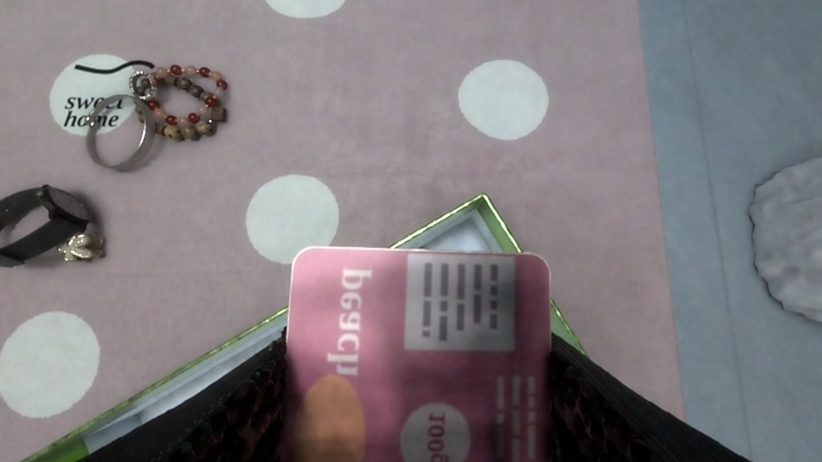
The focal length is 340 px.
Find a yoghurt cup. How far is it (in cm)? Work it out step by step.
Pixel: (369, 368)
Endpoints: (283, 389), (550, 389)
Span in the image = 550 - 283 = 267 px
Actual span: about 6.1 cm
Distance = focal length * actual span / span in the image = 340 * 6.1 / 267 = 7.8 cm
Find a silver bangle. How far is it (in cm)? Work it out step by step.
Pixel: (130, 161)
Endpoints: (117, 94), (122, 169)
Span in the image = sqrt((122 - 117)^2 + (169 - 94)^2) = 75 px
Actual span: about 6.0 cm
Distance = focal length * actual span / span in the image = 340 * 6.0 / 75 = 27.2 cm
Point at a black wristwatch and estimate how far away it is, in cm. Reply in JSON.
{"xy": [61, 217], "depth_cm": 23.0}
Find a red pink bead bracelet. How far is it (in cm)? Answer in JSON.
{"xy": [161, 113], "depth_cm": 26.5}
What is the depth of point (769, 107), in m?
0.75
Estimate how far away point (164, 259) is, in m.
0.25
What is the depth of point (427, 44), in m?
0.28
